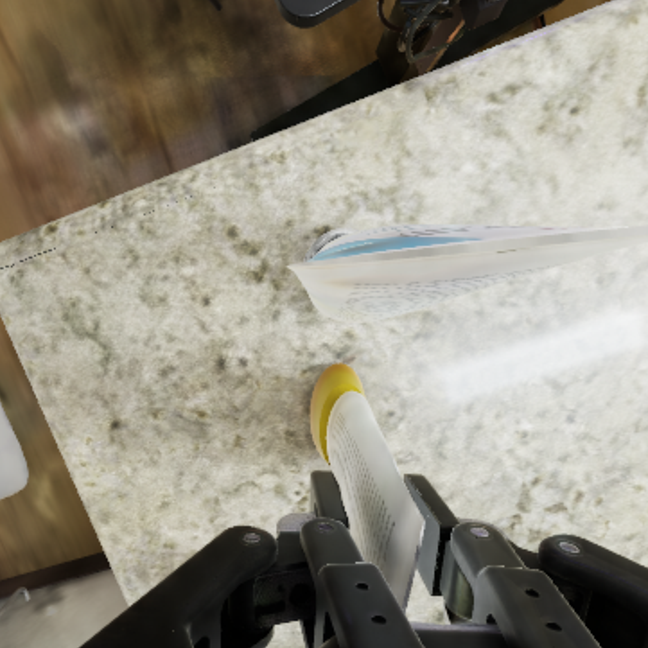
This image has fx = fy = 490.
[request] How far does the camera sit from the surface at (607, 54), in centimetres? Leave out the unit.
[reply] 26.7
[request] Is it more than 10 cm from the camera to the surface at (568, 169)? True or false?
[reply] true
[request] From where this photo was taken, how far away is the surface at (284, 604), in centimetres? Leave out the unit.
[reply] 10.6
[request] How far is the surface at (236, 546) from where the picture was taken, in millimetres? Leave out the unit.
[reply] 103
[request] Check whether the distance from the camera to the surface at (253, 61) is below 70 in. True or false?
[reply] true
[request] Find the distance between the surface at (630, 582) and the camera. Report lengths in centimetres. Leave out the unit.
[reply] 10.5
